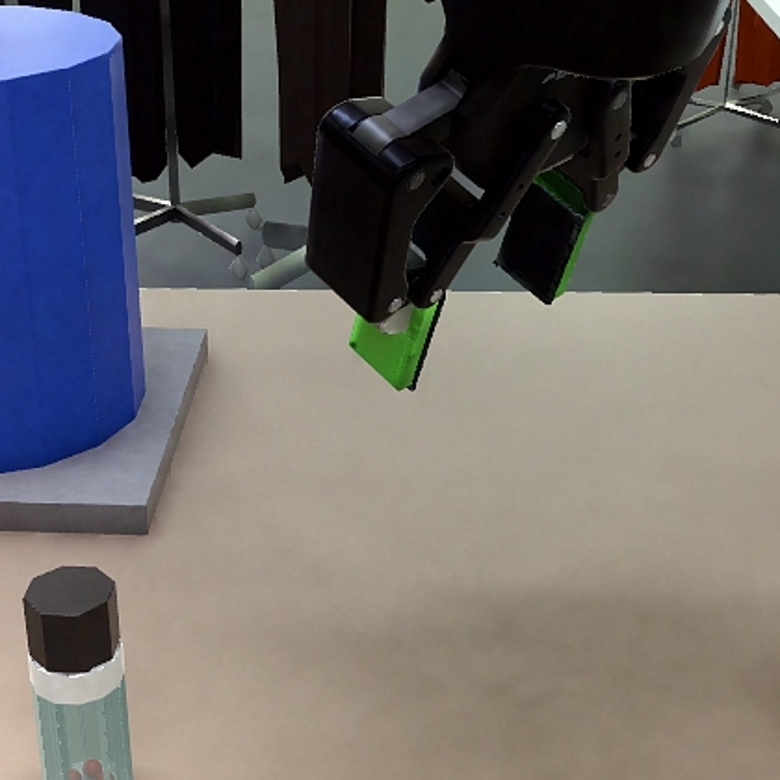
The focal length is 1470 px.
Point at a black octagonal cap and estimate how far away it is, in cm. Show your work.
Position in the image: (78, 623)
Endpoints: (67, 566), (76, 674)
Size in pixels = √((76 - 67)² + (674 - 566)²) = 108 px
Physical size ≈ 3.1 cm
Depth = focal length · physical size / size in pixels = 1470 · 3.1 / 108 = 42.2 cm
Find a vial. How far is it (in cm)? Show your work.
Position in the image: (95, 706)
Endpoints: (35, 716), (128, 709)
Size in pixels = √((128 - 35)² + (716 - 709)²) = 93 px
Physical size ≈ 2.7 cm
Depth = focal length · physical size / size in pixels = 1470 · 2.7 / 93 = 42.7 cm
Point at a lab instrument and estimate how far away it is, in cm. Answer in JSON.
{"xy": [117, 498], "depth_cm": 57.8}
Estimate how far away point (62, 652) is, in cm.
40.8
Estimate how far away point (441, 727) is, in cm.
47.8
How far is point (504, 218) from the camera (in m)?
0.393
